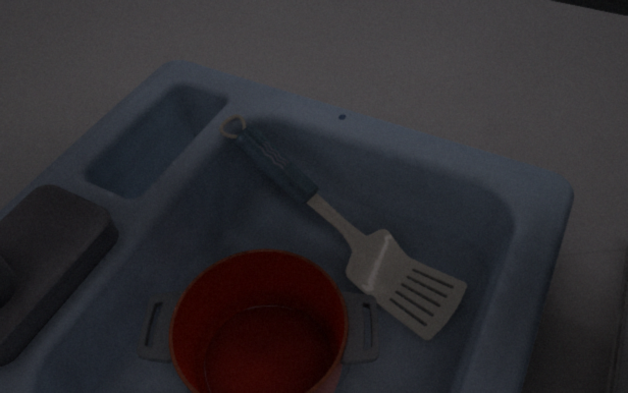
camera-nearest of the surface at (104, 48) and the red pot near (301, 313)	The red pot near (301, 313)
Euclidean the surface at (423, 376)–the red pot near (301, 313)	7.6 centimeters
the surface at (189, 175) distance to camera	31.5 centimeters
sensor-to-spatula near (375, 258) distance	33.3 centimeters
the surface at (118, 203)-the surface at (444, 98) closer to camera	The surface at (118, 203)
